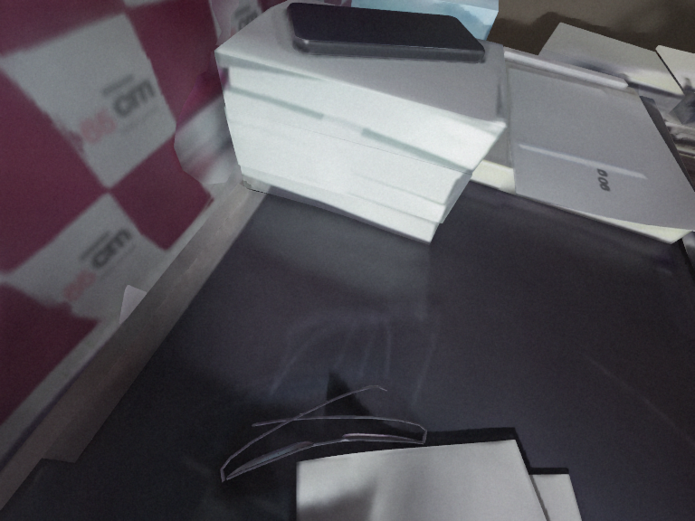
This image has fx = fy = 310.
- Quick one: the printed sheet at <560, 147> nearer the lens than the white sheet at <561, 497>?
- No.
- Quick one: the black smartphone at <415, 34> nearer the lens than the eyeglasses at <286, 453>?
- No.
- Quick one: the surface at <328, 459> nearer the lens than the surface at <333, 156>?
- Yes.
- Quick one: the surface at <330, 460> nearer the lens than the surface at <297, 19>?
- Yes.
